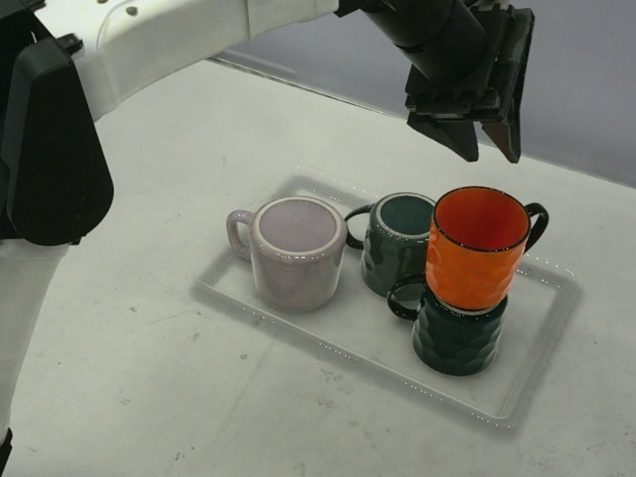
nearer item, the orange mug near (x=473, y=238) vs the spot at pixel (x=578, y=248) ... The orange mug near (x=473, y=238)
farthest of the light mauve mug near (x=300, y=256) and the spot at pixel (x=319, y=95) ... The spot at pixel (x=319, y=95)
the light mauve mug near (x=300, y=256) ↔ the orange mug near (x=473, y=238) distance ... 17.4 cm
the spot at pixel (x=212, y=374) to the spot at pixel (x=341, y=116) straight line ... 46.9 cm
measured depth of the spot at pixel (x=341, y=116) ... 121.3 cm
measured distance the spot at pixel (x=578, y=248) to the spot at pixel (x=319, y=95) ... 42.6 cm
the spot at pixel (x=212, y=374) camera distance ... 88.8 cm
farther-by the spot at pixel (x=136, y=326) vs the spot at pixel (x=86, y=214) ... 39.7 cm
